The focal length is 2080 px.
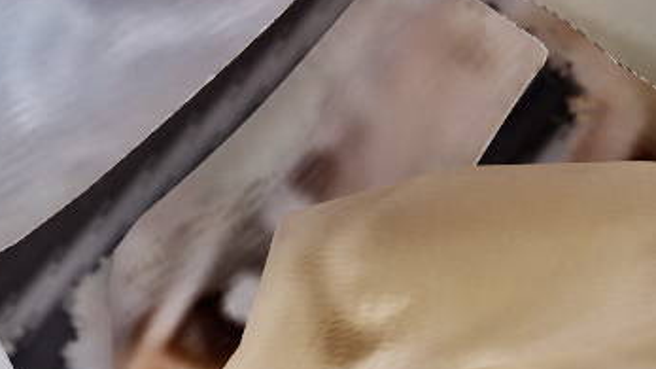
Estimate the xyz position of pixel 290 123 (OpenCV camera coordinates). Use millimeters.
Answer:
(-7, -11, 385)

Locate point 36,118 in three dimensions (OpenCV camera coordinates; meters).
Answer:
(-0.043, -0.010, 0.305)

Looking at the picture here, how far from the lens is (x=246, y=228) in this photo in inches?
15.33

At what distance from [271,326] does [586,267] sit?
0.04m

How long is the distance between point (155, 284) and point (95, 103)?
0.294 feet

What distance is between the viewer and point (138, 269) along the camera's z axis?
1.304ft

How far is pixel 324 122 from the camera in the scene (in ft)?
1.25

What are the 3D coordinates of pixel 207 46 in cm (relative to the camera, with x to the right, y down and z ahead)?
(-1.9, -2.1, 31.9)

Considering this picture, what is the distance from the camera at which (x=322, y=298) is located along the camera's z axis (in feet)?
0.97

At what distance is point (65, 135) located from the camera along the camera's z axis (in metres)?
0.31

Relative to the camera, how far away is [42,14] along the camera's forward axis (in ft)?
1.02

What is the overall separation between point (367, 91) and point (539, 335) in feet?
0.42

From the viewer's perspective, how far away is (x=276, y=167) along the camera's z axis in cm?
38.7

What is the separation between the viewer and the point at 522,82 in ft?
1.19

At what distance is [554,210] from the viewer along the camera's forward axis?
1.004ft
